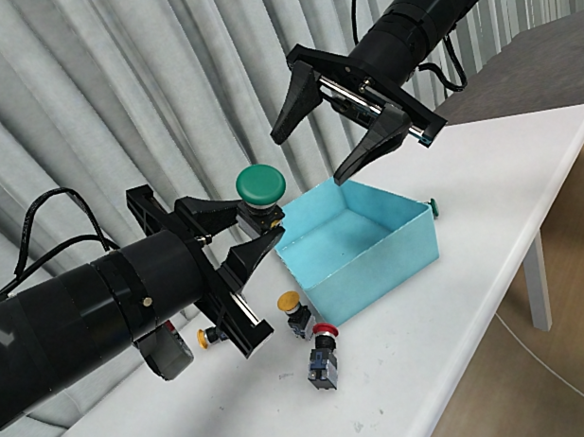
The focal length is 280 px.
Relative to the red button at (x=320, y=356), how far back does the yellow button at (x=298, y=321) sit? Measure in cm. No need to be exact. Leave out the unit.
6
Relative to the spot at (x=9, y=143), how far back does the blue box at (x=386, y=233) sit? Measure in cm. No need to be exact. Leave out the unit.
20
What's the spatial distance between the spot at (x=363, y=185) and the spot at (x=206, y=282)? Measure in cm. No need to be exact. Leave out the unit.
47
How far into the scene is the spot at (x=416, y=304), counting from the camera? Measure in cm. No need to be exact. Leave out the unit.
43
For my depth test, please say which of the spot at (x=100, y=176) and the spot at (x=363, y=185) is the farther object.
spot at (x=363, y=185)
